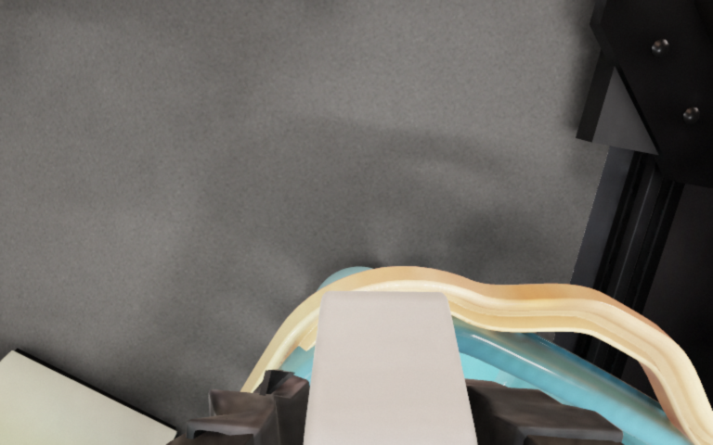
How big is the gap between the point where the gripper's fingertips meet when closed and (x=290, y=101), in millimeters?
195

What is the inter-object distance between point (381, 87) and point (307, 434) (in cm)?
22.3

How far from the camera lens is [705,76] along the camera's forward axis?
252mm

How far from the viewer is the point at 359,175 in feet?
0.922

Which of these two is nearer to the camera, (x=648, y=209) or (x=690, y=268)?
(x=648, y=209)

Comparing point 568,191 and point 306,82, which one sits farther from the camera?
point 568,191

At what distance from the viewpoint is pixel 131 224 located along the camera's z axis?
0.274m

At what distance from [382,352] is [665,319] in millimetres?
305

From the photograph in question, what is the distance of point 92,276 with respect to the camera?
0.916 feet

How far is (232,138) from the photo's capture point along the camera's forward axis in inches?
10.59

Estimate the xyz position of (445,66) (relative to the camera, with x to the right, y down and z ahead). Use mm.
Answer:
(43, -75, 272)

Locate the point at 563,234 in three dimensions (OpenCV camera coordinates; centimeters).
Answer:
(11.0, 0.6, 30.1)

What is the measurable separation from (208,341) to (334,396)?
0.239 m

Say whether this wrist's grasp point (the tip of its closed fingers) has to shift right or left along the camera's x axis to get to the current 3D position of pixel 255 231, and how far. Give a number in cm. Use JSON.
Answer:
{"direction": "left", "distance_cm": 5.5}

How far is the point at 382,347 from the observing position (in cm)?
8.1

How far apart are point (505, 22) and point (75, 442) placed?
10.88 inches

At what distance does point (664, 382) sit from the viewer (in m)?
0.175

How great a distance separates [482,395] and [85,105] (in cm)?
24.0

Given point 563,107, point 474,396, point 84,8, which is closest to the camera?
point 474,396

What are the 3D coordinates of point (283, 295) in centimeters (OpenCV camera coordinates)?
(-3.8, 3.8, 29.4)

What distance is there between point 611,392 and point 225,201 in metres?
0.186

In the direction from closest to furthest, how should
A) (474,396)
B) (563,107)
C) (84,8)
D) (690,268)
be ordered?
1. (474,396)
2. (84,8)
3. (563,107)
4. (690,268)

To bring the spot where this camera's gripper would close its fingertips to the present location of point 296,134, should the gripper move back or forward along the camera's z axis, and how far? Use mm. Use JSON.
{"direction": "forward", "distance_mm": 174}

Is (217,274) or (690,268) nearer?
(217,274)

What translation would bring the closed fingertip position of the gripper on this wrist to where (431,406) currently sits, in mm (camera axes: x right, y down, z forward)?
(5, -9, -27)

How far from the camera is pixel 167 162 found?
268 millimetres

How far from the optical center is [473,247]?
0.299 m
